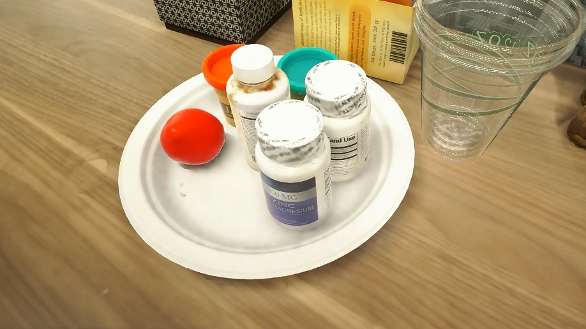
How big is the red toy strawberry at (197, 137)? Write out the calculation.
True size ≈ 4.6 cm
Opposite edges: (162, 127), (223, 145)
Apparent size = √((223 - 162)² + (145 - 127)²) = 64 px
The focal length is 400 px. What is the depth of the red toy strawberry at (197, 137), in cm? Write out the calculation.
Distance from the camera = focal length · true size / apparent size = 400 · 4.6 / 64 = 28.7 cm
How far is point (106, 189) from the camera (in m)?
0.30
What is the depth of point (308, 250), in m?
0.24
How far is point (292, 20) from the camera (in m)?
0.46
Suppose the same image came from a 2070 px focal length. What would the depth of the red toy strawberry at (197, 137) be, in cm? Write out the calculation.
Distance from the camera = focal length · true size / apparent size = 2070 · 4.6 / 64 = 148.8 cm
